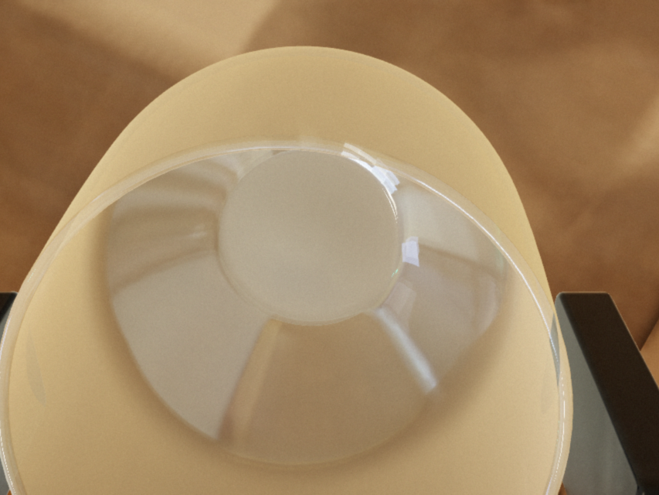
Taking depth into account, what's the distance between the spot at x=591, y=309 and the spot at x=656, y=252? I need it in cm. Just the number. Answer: 12
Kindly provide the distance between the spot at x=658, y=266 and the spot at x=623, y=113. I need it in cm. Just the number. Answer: 4
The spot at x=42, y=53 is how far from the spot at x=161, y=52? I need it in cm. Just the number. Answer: 3
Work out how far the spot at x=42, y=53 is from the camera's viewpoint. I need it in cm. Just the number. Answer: 20
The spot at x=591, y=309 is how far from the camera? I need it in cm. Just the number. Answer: 11
